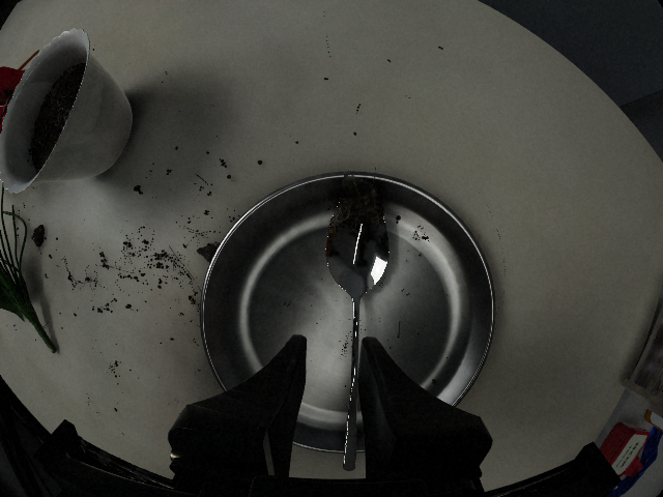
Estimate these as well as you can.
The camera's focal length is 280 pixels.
Operator: Could you estimate how far the dark soil located at (358, 195) is from the camera?
A. 9cm
B. 16cm
C. 5cm
D. 3cm
Robot: B. 16cm
Operator: Compute the depth of the white pot located at (105, 139) in camera coordinates.
A. 24cm
B. 15cm
Robot: B. 15cm
Operator: Estimate depth: the shiny metal spoon located at (364, 262).
A. 29cm
B. 18cm
Robot: B. 18cm
Operator: Need depth of the green plant located at (15, 295) from the camera.
A. 10cm
B. 24cm
C. 15cm
Robot: C. 15cm
